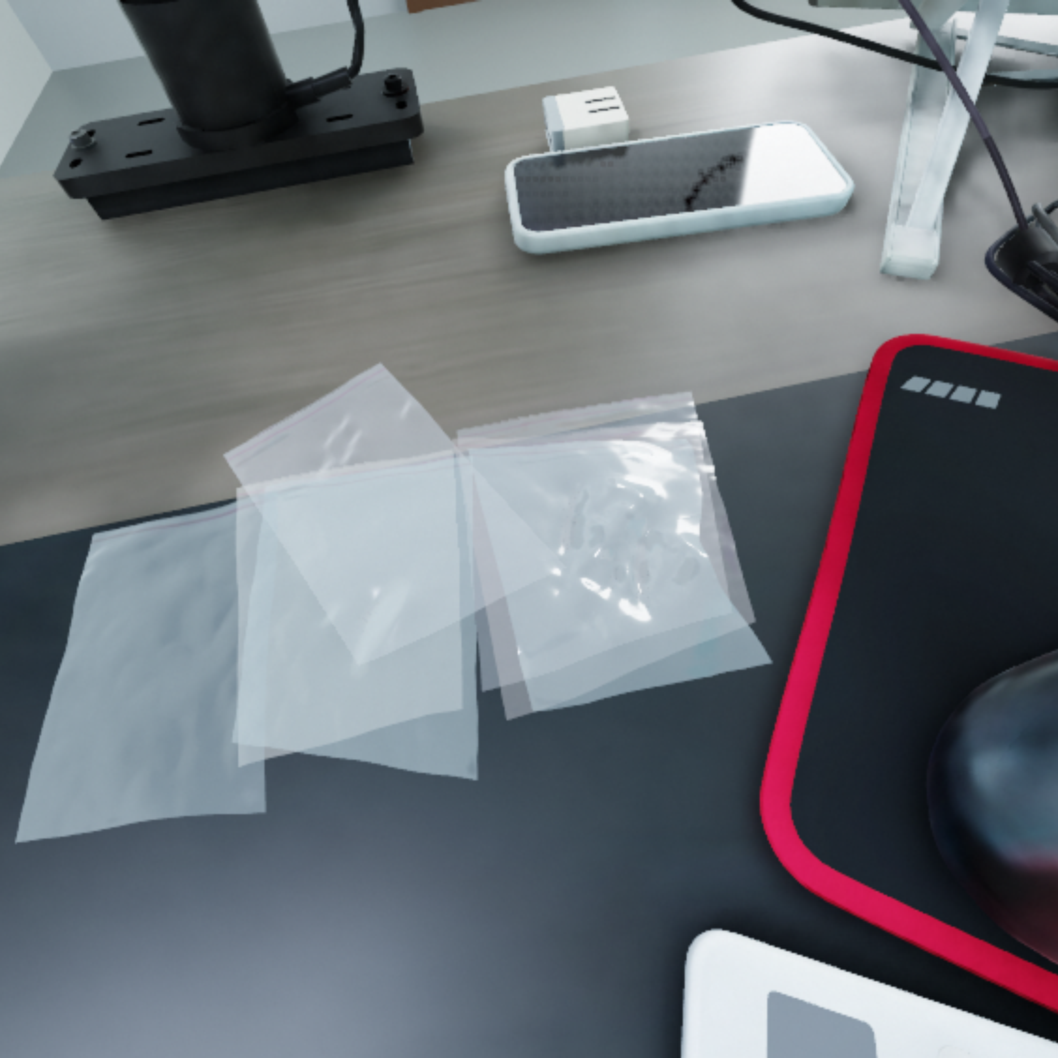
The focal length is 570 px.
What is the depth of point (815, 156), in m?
0.280
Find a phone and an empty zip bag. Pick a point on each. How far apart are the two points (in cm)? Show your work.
Phone: at (586, 188), depth ≈ 28.1 cm
Empty zip bag: at (372, 541), depth ≈ 18.2 cm
Gap across the image ≈ 19.1 cm
Depth gap = 28.1 - 18.2 = 9.9 cm
Straight-line distance = √(gap across the image² + depth gap²) = √(19.1² + 9.9²) = 21.5 cm
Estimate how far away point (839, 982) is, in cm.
11.2
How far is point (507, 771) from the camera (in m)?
0.151
